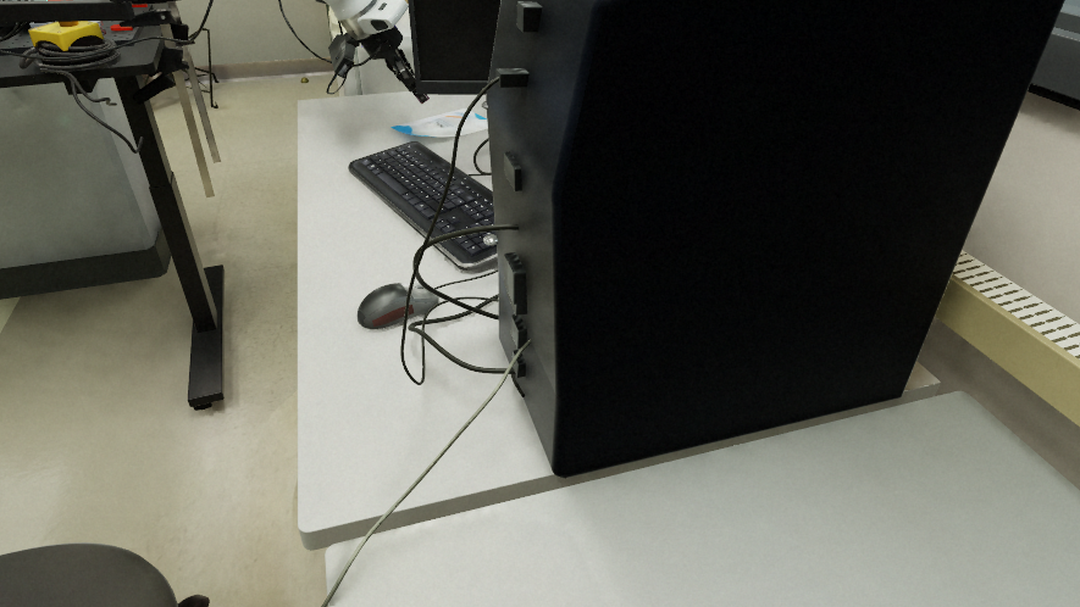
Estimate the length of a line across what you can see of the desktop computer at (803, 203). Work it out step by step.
True size ≈ 48.0 cm
Edges: (494, 207), (982, 201)
Apparent size = √((982 - 494)² + (207 - 201)²) = 488 px
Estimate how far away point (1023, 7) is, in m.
0.566
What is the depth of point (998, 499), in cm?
70.0
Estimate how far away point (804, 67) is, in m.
0.533
